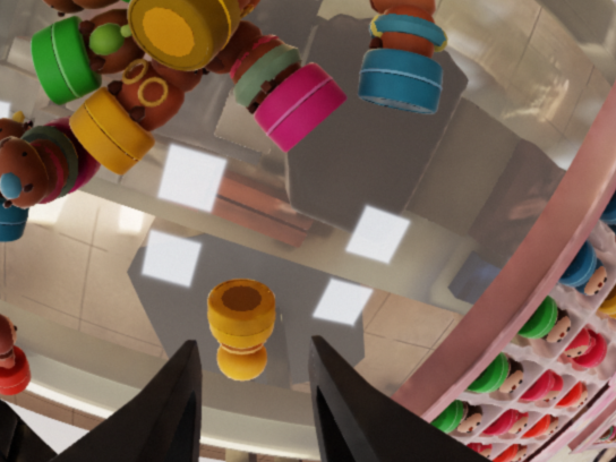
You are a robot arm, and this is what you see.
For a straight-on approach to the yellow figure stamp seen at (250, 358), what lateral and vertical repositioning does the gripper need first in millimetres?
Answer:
1 left, 16 down
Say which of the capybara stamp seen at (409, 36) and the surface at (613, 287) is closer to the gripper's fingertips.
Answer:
capybara stamp seen at (409, 36)
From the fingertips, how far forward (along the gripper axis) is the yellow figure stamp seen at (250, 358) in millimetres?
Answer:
13
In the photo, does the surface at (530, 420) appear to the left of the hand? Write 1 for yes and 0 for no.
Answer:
0
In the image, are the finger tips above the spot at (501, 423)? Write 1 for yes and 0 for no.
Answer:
1
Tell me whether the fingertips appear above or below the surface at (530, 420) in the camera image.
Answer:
above
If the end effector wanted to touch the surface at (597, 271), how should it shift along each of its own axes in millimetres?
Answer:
150 right, 12 up, 9 forward
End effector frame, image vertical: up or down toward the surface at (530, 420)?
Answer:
down
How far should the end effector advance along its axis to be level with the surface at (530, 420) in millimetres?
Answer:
13
